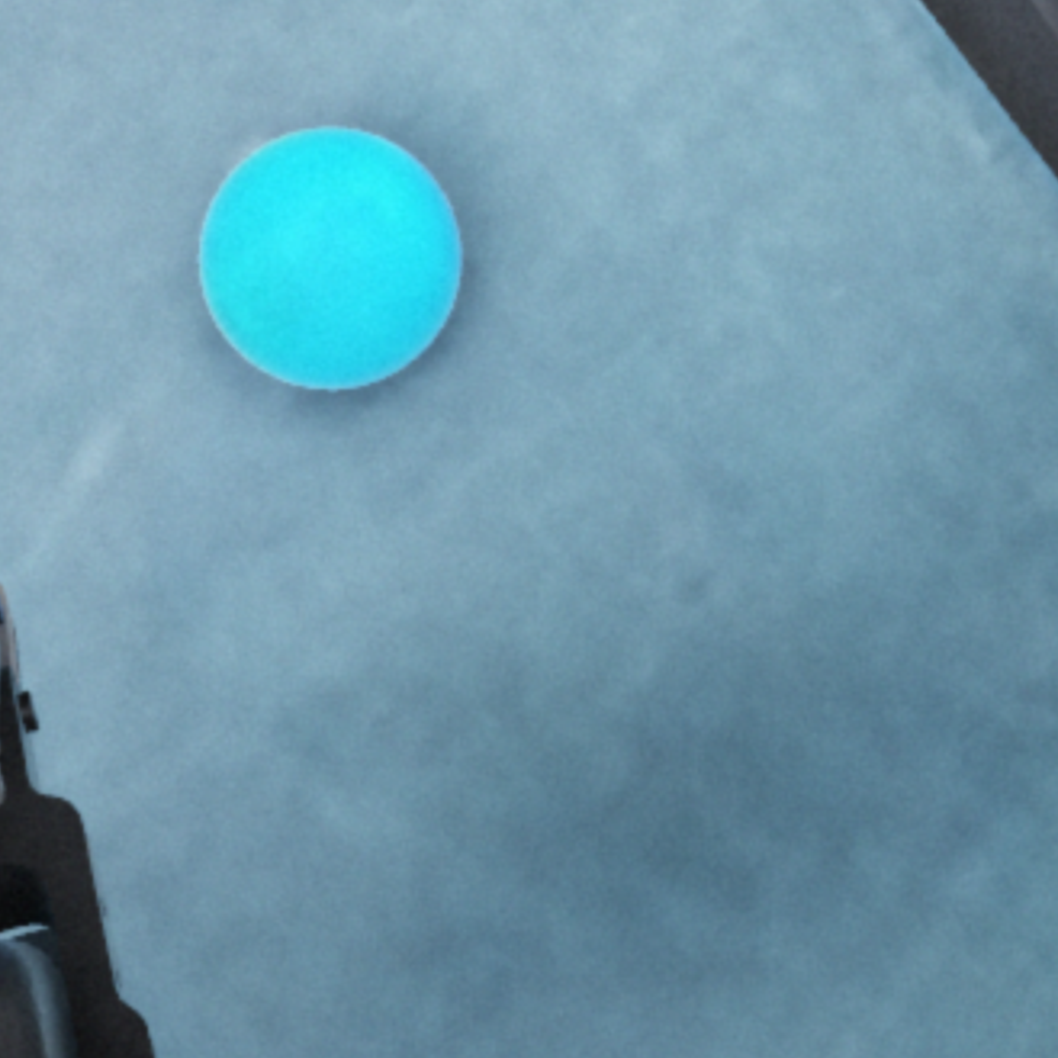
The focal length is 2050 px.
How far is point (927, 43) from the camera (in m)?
0.43
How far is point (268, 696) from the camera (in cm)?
41.1
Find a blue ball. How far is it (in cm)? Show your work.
Location: (281, 246)
Edge pixels: (199, 258), (459, 258)
Size in pixels = 459 - 199 = 260 px
Actual size ≈ 4.9 cm
Distance = focal length * actual size / size in pixels = 2050 * 4.9 / 260 = 38.6 cm
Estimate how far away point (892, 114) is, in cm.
42.9
